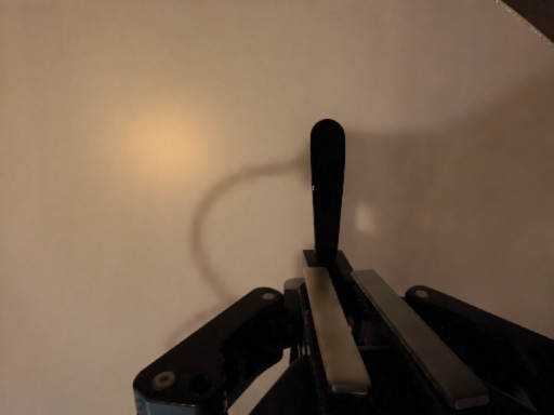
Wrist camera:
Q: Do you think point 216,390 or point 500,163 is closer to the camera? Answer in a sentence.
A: Of point 216,390 and point 500,163, the shallower in depth is point 216,390.
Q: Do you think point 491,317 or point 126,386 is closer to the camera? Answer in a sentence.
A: Of point 491,317 and point 126,386, the shallower in depth is point 491,317.
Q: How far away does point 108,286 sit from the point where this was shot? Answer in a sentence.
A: Point 108,286 lies at roughly 22 centimeters from the camera.
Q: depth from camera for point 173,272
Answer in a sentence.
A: Looking through the camera, point 173,272 is about 22 centimeters away.
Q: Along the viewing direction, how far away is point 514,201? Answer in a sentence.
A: As far as I can tell, point 514,201 is 21 centimeters from the camera.
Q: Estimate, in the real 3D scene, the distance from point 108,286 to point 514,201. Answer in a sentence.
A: Point 108,286 and point 514,201 are 29 centimeters apart.
